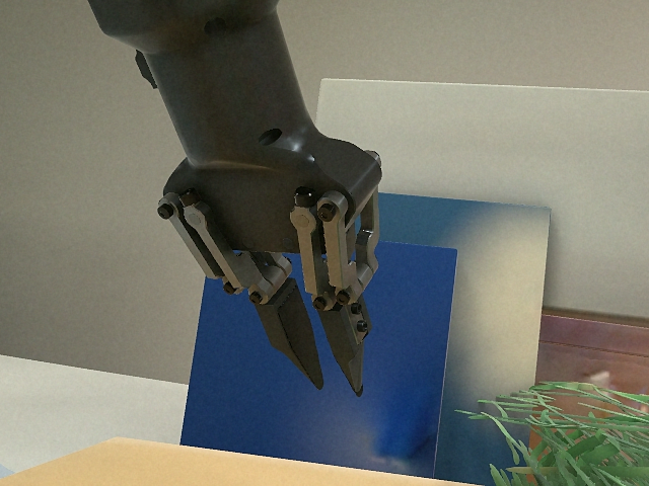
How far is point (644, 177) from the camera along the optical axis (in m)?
0.580

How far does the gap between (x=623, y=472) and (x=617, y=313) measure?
0.356m

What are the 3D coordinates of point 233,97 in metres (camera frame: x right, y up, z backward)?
(-0.030, 0.049, -0.219)

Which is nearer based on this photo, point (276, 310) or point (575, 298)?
point (276, 310)

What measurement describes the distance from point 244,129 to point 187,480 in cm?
21.6

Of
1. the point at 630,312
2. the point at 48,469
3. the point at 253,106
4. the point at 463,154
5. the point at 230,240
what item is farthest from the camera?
the point at 463,154

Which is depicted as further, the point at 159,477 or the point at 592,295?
the point at 592,295

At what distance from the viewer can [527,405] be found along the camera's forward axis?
0.468 m

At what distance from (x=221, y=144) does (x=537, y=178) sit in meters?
0.443

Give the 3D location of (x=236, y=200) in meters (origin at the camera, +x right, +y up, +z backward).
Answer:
(-0.034, 0.017, -0.257)

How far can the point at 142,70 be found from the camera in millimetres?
235

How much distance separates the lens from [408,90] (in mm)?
643

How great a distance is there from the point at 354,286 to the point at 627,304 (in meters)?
0.404

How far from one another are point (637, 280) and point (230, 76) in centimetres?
47.7

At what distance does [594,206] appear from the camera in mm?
587

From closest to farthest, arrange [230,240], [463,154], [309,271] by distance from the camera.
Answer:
[309,271] → [230,240] → [463,154]

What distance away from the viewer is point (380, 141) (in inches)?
25.32

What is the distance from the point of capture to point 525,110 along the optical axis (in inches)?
24.15

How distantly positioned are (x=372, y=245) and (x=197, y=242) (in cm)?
7.3

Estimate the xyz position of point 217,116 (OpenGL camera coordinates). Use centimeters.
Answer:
(-3.6, 4.3, -22.2)

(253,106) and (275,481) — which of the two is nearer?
(253,106)

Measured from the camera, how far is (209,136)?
0.227 meters

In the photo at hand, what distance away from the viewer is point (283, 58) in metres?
0.228
